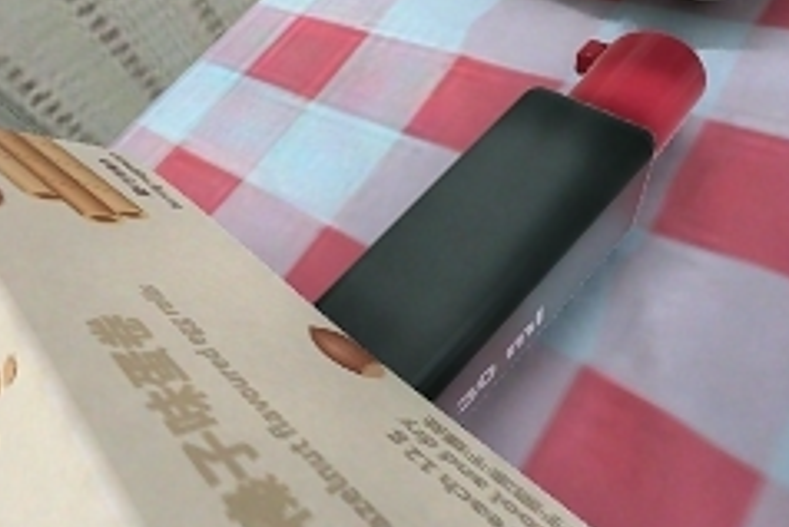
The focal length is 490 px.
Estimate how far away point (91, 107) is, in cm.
38.1
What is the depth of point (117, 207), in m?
0.098
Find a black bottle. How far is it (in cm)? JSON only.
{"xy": [429, 313], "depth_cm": 9.2}
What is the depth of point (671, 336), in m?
0.112
